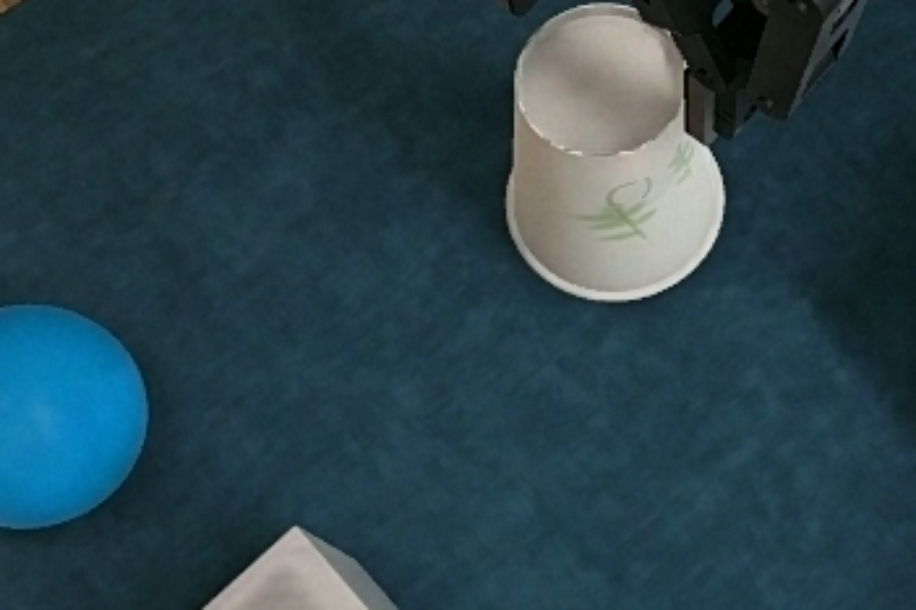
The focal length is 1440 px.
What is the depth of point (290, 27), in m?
0.52
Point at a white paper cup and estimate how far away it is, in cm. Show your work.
Pixel: (604, 97)
Edge pixels: (514, 152), (709, 152)
Size in pixels = 709 - 514 = 195 px
Physical size ≈ 6.2 cm
Depth = focal length * physical size / size in pixels = 1440 * 6.2 / 195 = 45.8 cm
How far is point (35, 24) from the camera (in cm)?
52.6
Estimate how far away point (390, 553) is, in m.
0.46
